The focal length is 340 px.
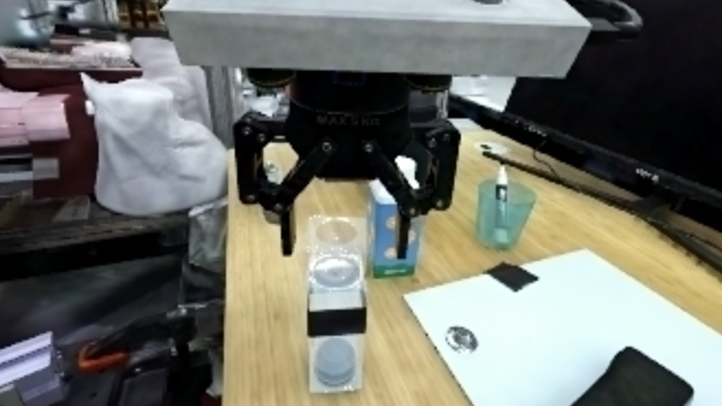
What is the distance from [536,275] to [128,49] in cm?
138.7

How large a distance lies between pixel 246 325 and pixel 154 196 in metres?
0.560

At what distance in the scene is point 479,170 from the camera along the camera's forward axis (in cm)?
75.7

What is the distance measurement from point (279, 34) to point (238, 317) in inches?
13.43

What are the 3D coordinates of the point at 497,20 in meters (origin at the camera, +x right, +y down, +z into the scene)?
(0.042, -0.057, 0.100)

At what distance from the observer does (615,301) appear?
41.8 centimetres

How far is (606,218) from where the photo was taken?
59.6cm

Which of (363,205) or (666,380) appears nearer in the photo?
(666,380)

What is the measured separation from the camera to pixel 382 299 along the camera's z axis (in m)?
0.408

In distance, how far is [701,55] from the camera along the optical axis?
0.507m

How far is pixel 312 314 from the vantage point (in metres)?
0.264

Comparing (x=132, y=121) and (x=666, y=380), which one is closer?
(x=666, y=380)

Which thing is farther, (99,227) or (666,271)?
(99,227)

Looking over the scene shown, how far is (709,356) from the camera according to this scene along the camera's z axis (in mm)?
360

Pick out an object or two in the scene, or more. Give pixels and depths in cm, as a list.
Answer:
- white bag (134, 121): 71.1 cm
- teal cup (492, 216): 47.6 cm

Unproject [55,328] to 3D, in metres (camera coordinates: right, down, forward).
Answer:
(-0.342, 0.135, 0.390)

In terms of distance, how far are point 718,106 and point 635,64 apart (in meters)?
0.148

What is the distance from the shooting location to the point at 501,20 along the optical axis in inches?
3.94
